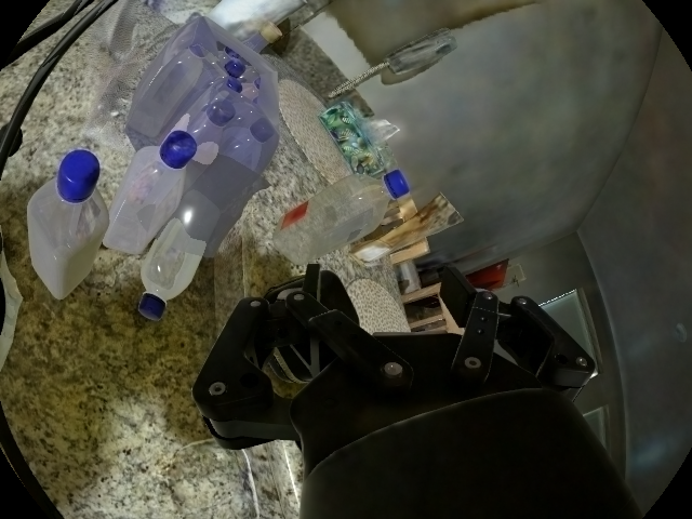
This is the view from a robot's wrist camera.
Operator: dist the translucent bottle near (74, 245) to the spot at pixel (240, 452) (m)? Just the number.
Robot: 0.306
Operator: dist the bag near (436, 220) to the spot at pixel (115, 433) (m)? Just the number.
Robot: 0.617
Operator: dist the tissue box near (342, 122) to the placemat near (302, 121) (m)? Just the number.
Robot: 0.149
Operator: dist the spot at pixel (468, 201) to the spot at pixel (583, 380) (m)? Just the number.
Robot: 1.854
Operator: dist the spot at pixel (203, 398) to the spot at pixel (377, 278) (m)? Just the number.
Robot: 0.566
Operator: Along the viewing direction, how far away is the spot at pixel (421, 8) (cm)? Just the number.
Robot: 54.2
